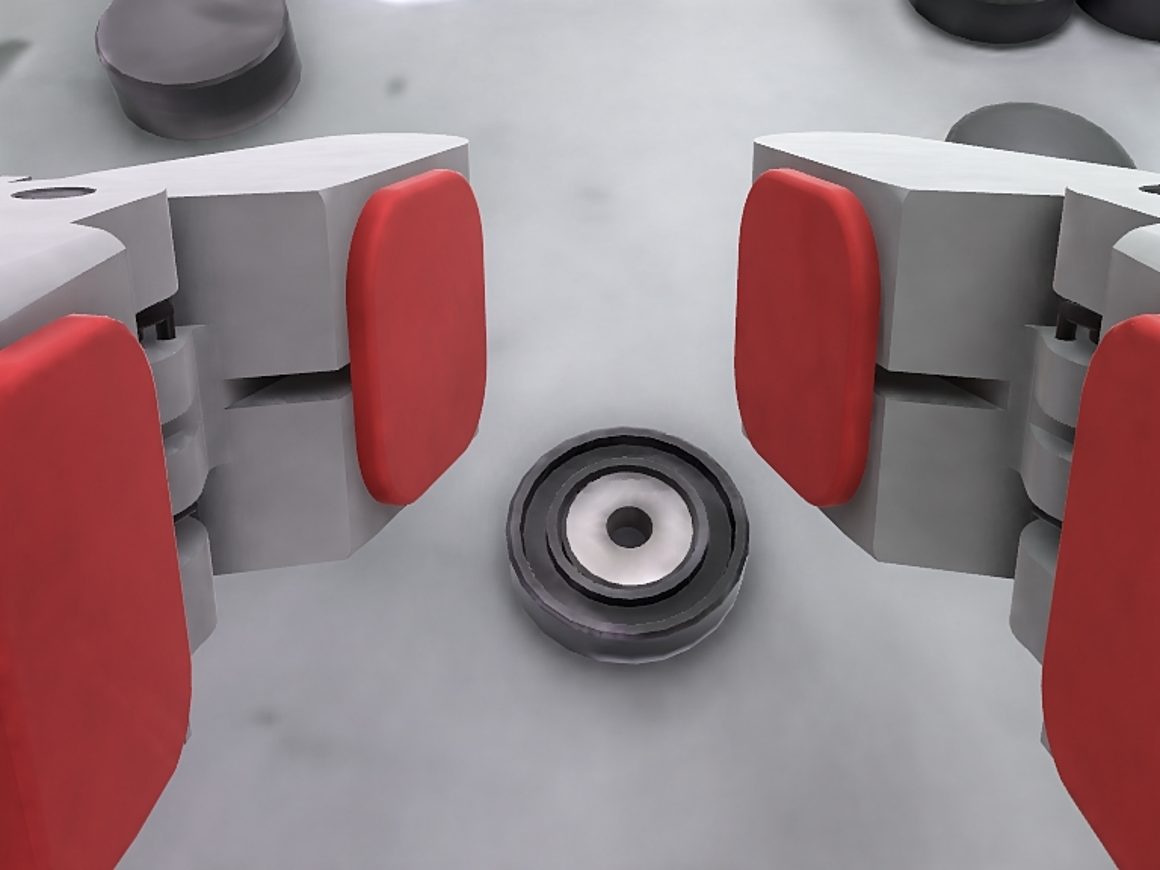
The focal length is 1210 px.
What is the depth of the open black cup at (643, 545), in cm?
16.6
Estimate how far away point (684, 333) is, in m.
0.196
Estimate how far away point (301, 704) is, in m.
0.162
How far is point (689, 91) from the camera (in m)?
0.227
